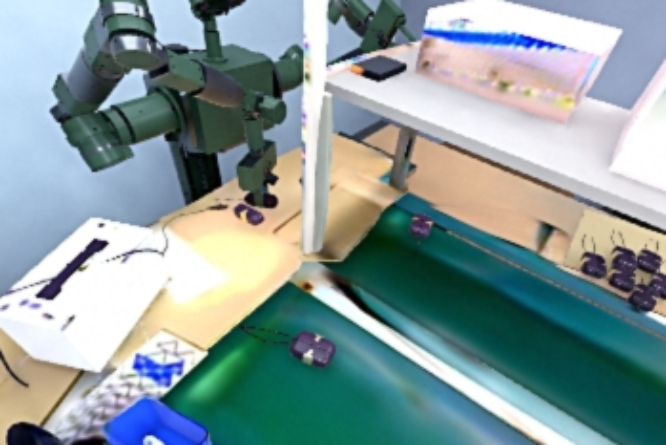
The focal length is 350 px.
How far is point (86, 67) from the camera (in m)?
0.605
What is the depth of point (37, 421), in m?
0.619
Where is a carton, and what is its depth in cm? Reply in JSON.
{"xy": [535, 41], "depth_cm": 63.5}
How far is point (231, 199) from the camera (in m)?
1.095
